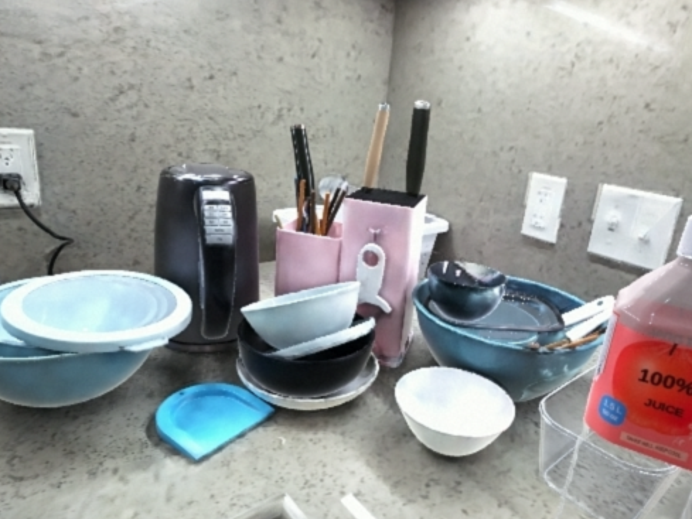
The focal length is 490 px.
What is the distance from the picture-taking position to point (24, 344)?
0.495 metres

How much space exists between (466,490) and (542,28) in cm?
74.8

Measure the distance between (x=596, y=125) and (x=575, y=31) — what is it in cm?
15.7

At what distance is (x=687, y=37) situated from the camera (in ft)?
2.187

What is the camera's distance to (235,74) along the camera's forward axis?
0.926 m

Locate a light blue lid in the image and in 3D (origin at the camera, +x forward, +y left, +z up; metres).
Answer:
(64, 301), at (0.560, 0.306, -0.046)

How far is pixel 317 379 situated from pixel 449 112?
0.681 metres

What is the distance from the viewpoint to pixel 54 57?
75.7 cm

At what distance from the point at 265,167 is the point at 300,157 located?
9.92 inches

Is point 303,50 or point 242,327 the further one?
point 303,50

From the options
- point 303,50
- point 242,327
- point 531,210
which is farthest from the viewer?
point 303,50

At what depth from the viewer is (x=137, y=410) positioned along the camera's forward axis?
22.47 inches

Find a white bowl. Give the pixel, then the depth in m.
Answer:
(446, 400), 0.582 m

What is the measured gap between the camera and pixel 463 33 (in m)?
0.962

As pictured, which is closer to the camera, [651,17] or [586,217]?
[651,17]

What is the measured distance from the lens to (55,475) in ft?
1.550

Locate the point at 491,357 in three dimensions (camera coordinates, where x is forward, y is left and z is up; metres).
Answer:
(0.564, -0.170, -0.113)

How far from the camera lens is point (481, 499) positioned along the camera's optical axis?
47.2 cm

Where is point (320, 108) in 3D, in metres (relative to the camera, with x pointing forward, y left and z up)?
(1.057, 0.052, 0.321)
